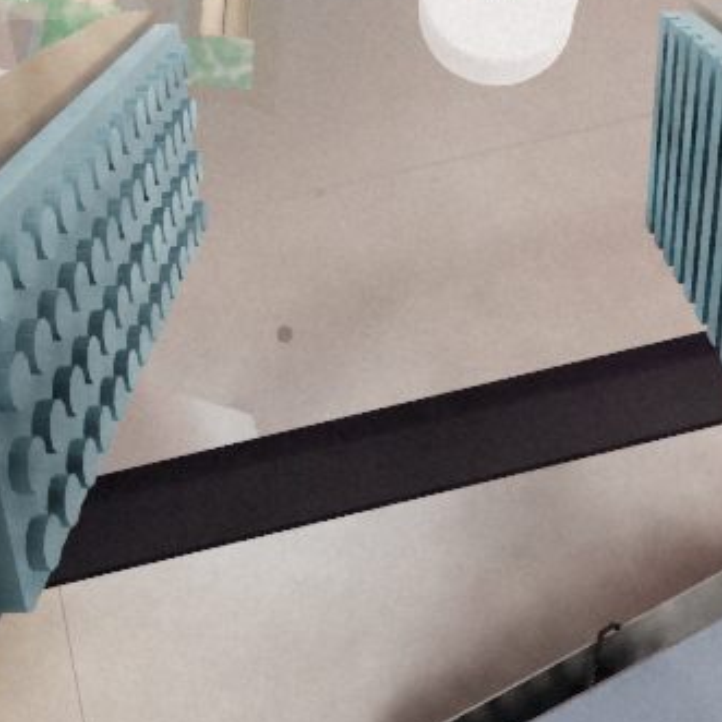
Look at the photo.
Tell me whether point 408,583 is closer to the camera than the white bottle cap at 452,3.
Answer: no
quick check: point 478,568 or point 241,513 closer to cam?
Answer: point 241,513
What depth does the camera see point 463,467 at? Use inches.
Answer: 7.6 inches
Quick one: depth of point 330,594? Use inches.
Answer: 38.6 inches
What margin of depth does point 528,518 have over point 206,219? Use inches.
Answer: 34.1 inches
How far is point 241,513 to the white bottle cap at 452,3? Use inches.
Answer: 4.0 inches
